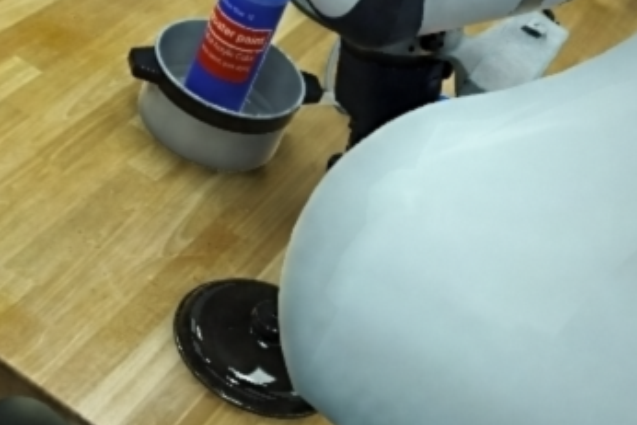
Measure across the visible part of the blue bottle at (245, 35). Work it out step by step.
Real size ≈ 5.0 cm
Edges: (208, 21), (269, 45)
Size in pixels = √((269 - 208)² + (45 - 21)²) = 66 px
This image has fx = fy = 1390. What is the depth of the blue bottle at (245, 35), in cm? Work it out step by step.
Distance from the camera = focal length × real size / size in pixels = 1390 × 5.0 / 66 = 105.3 cm
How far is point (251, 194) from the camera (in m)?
1.073
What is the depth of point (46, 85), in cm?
109.8
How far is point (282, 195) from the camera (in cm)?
108.4
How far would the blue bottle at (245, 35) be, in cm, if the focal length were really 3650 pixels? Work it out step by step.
Distance from the camera = focal length × real size / size in pixels = 3650 × 5.0 / 66 = 276.5 cm
